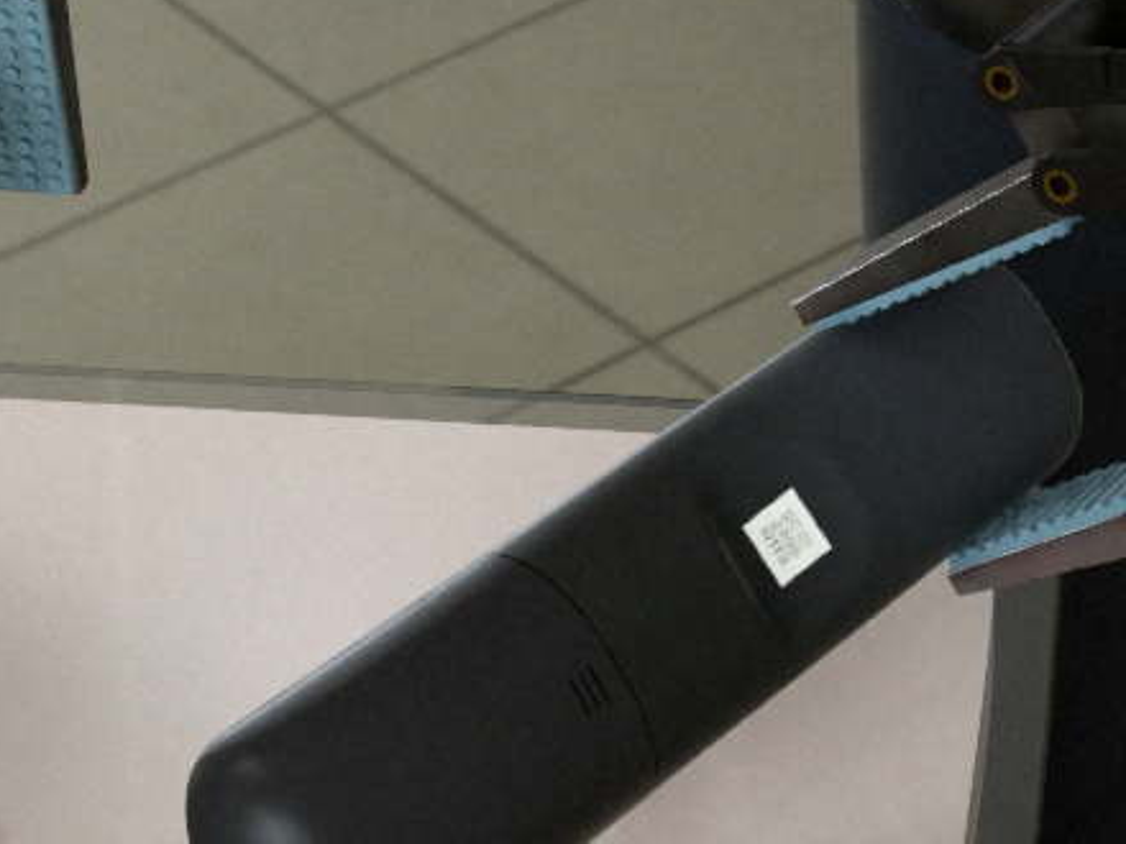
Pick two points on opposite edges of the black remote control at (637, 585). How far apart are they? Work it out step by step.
Real size ≈ 4.9 cm
Endpoints: (573, 491), (734, 727)
Size in pixels = √((734 - 573)² + (727 - 491)²) = 286 px
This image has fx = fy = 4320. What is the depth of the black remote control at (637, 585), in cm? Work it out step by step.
Distance = focal length × real size / size in pixels = 4320 × 4.9 / 286 = 74.0 cm
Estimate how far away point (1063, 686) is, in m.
1.17
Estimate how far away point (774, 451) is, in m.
0.76
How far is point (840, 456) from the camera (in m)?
0.76
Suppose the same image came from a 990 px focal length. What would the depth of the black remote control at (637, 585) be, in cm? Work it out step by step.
Distance = focal length × real size / size in pixels = 990 × 4.9 / 286 = 17.0 cm
